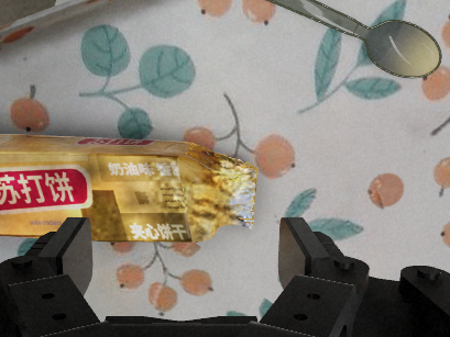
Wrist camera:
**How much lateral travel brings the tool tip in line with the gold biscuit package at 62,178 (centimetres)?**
7.4 left

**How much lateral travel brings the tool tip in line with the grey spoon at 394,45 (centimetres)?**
12.9 right

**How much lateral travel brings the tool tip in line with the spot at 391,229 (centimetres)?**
14.0 right

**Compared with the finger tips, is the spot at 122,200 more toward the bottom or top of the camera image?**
top

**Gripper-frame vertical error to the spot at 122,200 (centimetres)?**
2.4 down

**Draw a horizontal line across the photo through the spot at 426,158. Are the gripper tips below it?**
yes

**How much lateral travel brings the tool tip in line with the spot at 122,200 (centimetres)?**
3.9 left

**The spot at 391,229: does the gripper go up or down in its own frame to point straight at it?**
down

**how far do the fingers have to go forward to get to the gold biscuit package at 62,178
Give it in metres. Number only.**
0.135

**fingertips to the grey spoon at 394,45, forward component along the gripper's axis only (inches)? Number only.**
7.0

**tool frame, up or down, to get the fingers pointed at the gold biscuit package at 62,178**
down

